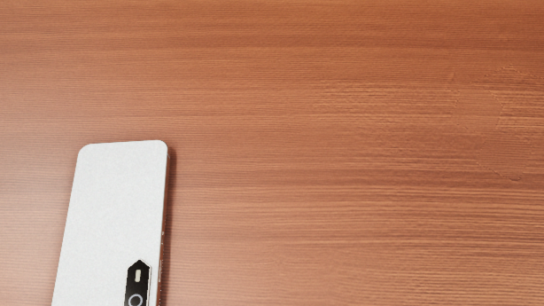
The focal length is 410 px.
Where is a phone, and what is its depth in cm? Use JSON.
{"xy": [132, 183], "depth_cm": 30.5}
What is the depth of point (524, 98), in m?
0.338
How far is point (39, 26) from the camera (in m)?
0.385
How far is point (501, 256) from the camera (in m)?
0.285
